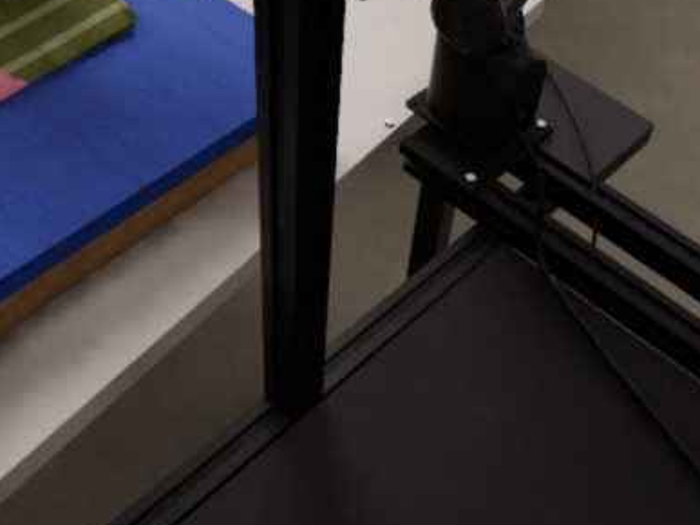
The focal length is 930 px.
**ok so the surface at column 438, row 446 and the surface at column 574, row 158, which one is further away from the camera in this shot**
surface at column 574, row 158

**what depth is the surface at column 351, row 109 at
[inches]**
35.1

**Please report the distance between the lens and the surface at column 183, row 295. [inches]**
29.2

